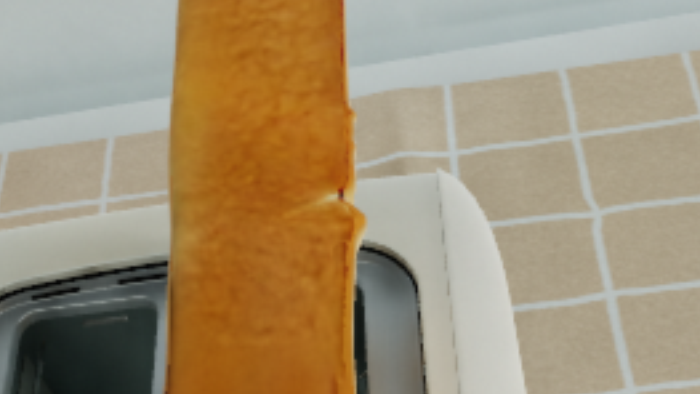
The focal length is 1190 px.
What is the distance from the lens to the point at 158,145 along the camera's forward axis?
1.647 feet

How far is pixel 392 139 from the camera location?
18.93 inches

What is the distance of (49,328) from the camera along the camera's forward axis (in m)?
0.25

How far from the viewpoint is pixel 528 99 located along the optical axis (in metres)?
0.48

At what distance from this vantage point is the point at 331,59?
11.5cm

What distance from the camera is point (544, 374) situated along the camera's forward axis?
1.305ft

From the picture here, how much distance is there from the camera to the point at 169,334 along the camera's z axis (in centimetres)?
9.6

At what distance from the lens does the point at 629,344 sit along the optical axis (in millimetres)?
401
